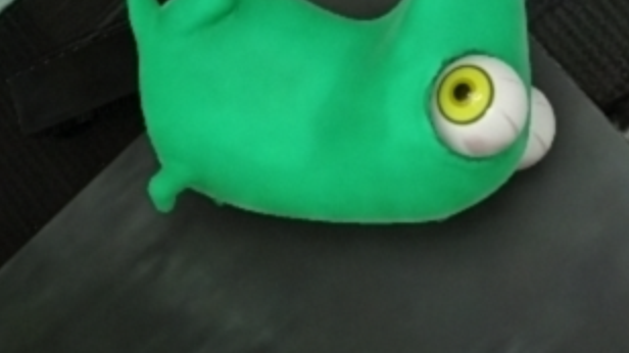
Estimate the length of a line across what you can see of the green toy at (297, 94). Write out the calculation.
Physical size ~ 11.3 cm
Edge pixels: (145, 116), (528, 62)
Apparent size = sqrt((528 - 145)**2 + (116 - 62)**2) = 387 px
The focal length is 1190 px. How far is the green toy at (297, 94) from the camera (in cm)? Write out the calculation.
Depth = focal length * physical size / apparent size = 1190 * 11.3 / 387 = 34.7 cm
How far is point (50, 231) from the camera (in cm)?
41.1
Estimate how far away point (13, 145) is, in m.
1.247
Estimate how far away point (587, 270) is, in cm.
36.9
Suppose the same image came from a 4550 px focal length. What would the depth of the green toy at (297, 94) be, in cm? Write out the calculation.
Depth = focal length * physical size / apparent size = 4550 * 11.3 / 387 = 132.9 cm
